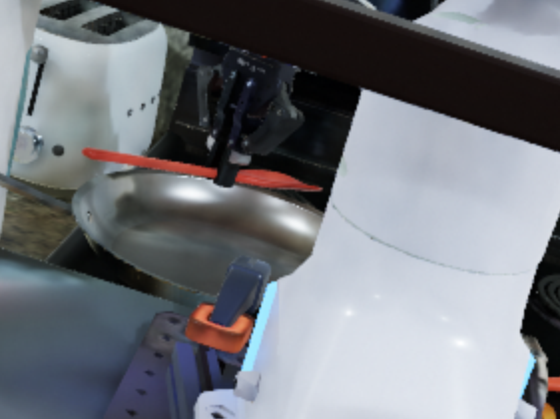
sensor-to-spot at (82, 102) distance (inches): 56.0
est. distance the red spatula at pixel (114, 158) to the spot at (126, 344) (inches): 12.7
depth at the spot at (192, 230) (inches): 51.0
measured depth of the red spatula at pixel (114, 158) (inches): 42.6
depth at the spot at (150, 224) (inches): 50.4
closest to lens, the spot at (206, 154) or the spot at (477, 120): spot at (477, 120)
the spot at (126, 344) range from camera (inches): 31.2
